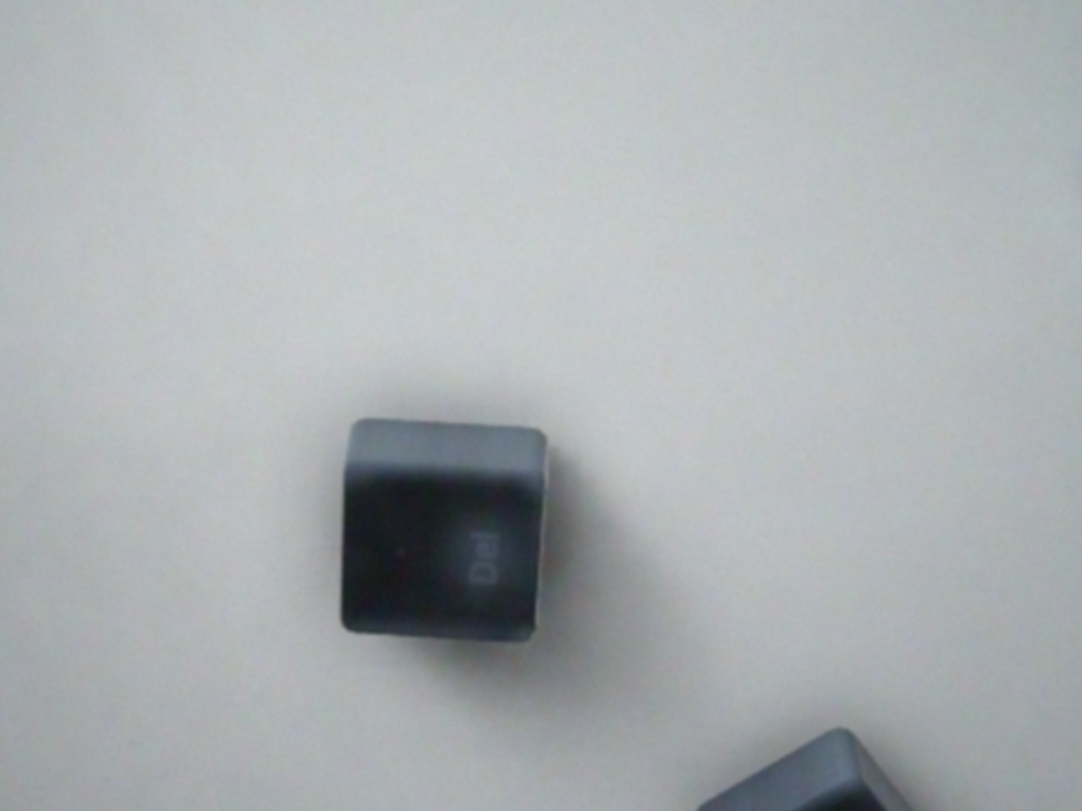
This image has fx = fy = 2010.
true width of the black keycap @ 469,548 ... 0.016 m.
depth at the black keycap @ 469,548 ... 0.157 m.
